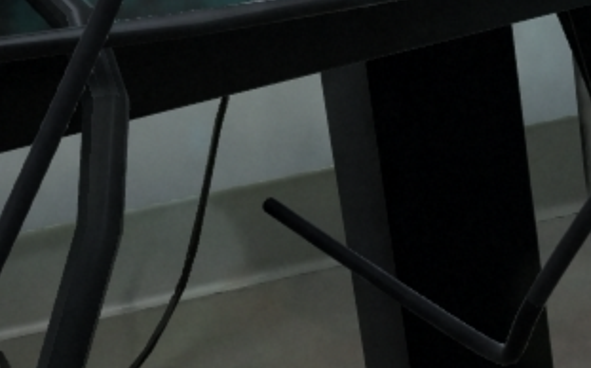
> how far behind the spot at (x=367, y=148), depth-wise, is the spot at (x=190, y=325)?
1.37 m
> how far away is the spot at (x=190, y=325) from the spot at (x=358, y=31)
1.73 m
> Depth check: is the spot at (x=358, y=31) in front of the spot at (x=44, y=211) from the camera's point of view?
yes
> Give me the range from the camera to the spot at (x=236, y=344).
2.15 m
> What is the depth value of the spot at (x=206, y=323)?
2.20 m
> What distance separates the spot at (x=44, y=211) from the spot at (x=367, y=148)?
1.40 m
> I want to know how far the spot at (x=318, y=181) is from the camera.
2.25 m
